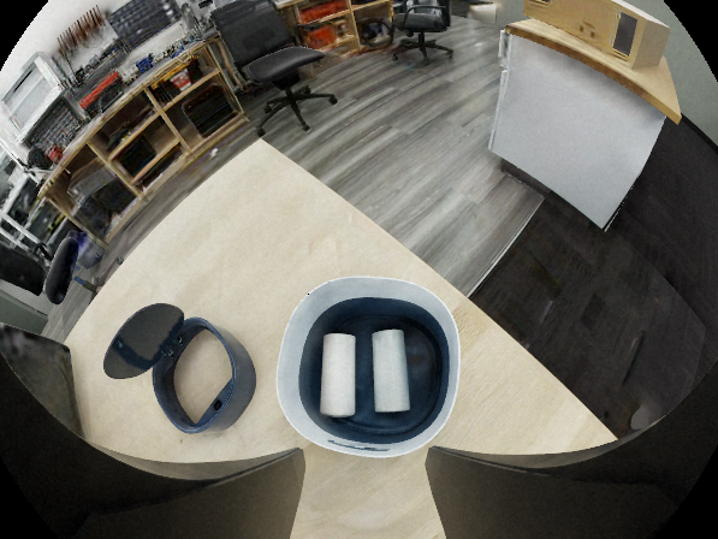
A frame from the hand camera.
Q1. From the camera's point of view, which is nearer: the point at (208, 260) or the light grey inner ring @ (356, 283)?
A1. the light grey inner ring @ (356, 283)

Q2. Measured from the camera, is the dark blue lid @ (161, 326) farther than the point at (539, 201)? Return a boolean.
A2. false

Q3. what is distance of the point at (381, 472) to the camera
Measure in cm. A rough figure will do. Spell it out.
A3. twenty-three centimetres

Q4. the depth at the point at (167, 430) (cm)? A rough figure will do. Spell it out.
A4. twenty-eight centimetres

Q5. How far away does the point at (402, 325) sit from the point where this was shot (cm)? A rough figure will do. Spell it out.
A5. twenty-nine centimetres

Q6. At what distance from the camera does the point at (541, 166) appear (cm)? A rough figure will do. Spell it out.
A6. one hundred seventeen centimetres

